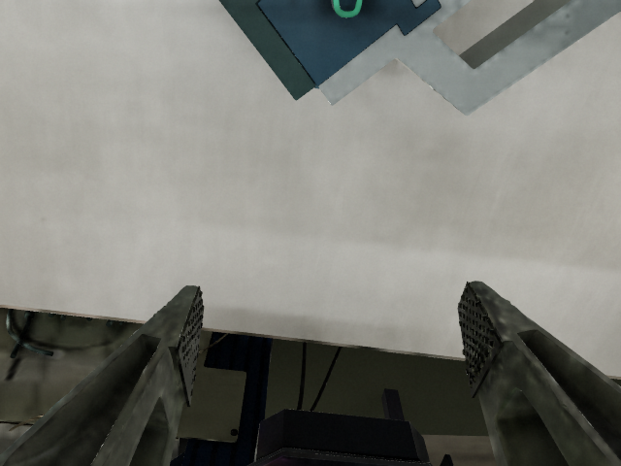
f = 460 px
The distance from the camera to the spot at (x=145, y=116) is 0.28 m.
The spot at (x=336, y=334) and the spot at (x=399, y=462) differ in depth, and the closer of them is the spot at (x=399, y=462).
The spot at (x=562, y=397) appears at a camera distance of 0.08 m.
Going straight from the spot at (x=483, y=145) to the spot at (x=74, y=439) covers 0.27 m.
